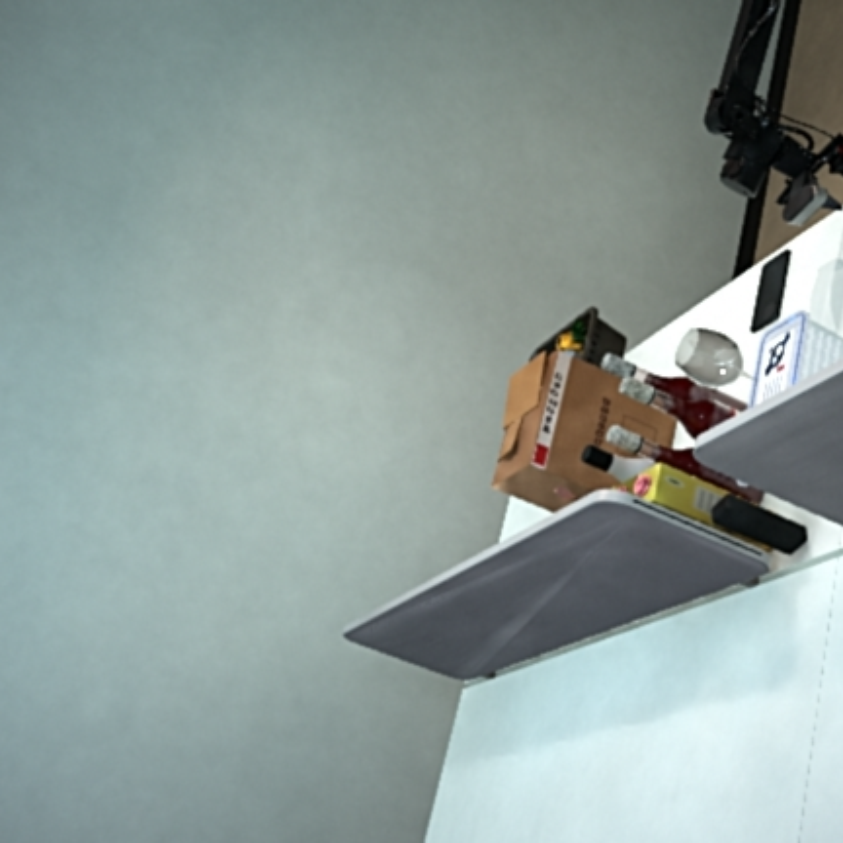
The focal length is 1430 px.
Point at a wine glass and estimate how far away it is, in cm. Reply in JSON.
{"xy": [724, 367], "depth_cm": 243.8}
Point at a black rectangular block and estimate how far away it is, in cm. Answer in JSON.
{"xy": [779, 527], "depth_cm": 225.9}
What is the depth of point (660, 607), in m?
2.561
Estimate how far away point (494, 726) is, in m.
3.133
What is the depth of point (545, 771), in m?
2.818
